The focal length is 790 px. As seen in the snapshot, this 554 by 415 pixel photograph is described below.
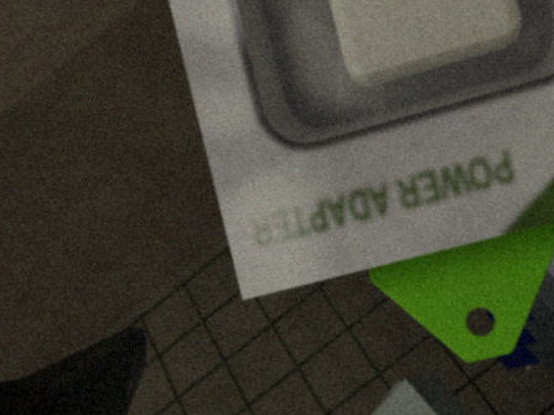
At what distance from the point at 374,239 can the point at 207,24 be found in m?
0.056

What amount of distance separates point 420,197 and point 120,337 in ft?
0.216

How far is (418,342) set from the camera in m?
0.599

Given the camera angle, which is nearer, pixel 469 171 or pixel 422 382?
pixel 469 171

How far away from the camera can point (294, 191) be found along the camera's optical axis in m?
0.159

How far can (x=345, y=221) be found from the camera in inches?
6.17

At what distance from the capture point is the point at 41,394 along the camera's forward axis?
0.306ft

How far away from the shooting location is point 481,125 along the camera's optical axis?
0.151m

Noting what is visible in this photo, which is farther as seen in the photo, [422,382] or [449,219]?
[422,382]

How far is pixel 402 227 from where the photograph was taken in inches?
6.07

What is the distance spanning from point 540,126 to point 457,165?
1.7cm

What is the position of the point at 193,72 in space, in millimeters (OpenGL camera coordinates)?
(-17, 28, -165)

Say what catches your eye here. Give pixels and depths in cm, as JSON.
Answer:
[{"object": "charger box", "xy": [485, 78], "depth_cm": 15.1}]

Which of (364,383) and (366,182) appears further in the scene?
(364,383)

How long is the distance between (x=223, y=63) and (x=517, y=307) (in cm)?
8.0

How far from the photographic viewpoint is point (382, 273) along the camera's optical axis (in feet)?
0.555

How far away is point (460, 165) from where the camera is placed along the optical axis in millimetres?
152

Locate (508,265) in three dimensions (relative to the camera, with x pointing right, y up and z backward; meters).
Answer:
(0.049, -0.012, -0.163)
